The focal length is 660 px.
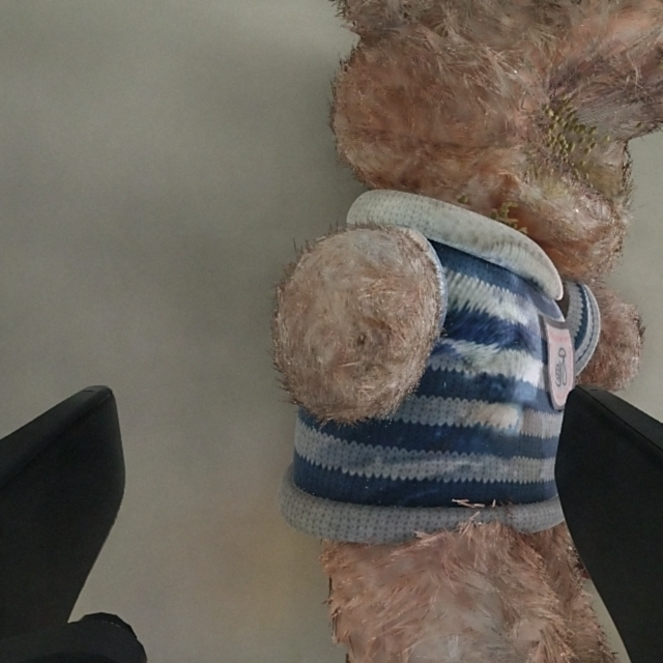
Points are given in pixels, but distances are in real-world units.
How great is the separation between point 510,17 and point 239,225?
0.125 metres

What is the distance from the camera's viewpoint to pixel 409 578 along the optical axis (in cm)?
17.6

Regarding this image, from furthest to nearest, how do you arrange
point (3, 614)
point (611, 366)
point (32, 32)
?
point (611, 366), point (32, 32), point (3, 614)

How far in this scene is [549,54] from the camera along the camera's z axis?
0.189m

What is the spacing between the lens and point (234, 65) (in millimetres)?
264

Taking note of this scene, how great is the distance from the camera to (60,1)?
24.7 centimetres

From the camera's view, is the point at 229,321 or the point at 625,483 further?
the point at 229,321

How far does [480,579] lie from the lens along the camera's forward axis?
17.3 centimetres

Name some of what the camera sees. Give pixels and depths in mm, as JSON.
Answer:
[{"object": "teddy bear", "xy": [532, 103], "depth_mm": 187}]

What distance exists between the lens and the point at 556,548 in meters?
0.237

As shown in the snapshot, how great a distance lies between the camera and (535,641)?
171mm

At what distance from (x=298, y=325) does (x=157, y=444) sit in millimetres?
150

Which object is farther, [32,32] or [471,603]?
[32,32]

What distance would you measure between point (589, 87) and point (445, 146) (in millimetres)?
52

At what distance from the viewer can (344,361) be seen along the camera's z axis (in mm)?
125

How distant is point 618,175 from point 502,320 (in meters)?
0.089

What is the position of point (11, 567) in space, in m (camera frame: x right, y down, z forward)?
(-0.040, 0.029, 0.083)

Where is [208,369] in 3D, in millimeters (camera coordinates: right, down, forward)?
(-49, 15, 264)
